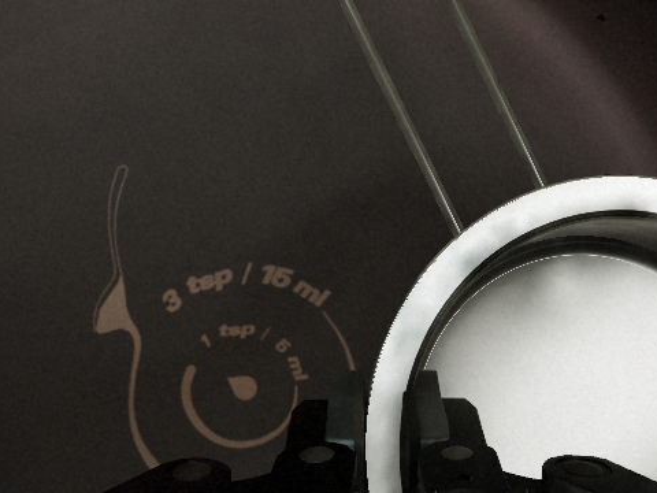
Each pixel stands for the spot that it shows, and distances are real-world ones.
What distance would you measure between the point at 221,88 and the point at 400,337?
98 mm

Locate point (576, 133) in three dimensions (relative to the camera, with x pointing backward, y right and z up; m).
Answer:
(-0.257, 0.066, 0.030)

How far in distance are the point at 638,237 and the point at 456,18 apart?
0.204 ft

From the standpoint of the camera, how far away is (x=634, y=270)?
0.21m

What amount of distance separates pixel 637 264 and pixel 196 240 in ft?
0.35

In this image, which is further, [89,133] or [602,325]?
[89,133]

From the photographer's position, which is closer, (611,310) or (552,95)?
(611,310)

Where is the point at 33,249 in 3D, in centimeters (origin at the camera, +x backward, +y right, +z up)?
(-24.0, -7.2, -0.1)

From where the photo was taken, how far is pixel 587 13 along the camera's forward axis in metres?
0.25

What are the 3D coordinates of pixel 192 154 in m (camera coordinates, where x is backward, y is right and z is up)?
(-0.245, -0.034, 0.023)

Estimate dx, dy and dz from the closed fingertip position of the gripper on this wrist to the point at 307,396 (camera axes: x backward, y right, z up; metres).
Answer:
(-0.050, -0.017, -0.004)

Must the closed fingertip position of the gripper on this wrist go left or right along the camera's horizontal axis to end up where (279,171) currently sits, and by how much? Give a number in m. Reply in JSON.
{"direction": "left", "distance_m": 0.024}

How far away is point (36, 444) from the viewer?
237mm

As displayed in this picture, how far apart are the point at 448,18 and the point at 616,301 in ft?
0.30

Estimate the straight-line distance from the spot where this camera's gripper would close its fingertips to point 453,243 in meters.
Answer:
0.04

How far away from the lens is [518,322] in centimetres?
20.5

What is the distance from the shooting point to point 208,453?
241 mm

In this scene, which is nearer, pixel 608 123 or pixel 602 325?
pixel 602 325

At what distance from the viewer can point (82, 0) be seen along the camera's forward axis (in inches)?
9.64

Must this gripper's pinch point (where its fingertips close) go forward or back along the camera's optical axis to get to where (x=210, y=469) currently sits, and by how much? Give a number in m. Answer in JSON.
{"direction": "back", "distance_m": 0.050}

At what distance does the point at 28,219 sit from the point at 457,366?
111 mm

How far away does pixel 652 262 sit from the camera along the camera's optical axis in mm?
209

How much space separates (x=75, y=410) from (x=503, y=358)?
105 millimetres

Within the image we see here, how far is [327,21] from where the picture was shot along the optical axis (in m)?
0.25

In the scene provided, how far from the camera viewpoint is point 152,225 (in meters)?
0.24
